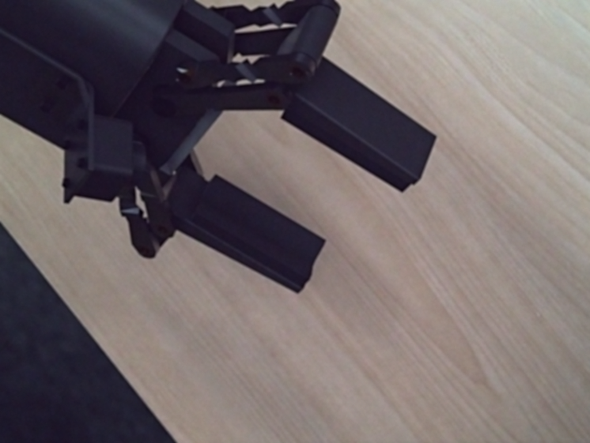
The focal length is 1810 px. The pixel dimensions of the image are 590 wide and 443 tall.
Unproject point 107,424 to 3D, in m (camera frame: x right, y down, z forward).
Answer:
(-0.148, 0.160, 1.431)

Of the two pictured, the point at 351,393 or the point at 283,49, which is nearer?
the point at 283,49

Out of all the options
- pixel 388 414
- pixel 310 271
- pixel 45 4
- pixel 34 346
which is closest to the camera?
pixel 45 4

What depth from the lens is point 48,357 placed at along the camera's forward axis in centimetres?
144.8

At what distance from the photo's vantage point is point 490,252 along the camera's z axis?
809mm

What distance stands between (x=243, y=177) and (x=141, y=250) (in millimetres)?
95

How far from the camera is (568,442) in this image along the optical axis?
78.3 centimetres

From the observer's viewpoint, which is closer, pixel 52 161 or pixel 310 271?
pixel 310 271

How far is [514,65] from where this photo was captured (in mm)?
833

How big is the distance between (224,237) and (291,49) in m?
0.12

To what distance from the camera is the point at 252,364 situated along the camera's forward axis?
2.625 ft

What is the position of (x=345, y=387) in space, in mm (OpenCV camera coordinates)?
(22, 73, 795)

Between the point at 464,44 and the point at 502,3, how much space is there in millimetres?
27

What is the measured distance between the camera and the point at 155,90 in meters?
0.67

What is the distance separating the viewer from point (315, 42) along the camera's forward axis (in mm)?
629

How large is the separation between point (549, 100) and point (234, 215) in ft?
0.58

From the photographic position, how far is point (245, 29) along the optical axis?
2.771ft

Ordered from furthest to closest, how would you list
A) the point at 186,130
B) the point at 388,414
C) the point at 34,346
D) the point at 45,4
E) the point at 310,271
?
the point at 34,346 > the point at 388,414 > the point at 310,271 > the point at 186,130 > the point at 45,4

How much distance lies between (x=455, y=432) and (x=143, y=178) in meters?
0.19

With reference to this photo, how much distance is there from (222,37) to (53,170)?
7.70 inches

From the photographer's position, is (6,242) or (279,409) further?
(6,242)

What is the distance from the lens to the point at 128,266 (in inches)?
32.11

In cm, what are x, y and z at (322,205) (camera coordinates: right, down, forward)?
(1.3, -0.7, 81.9)
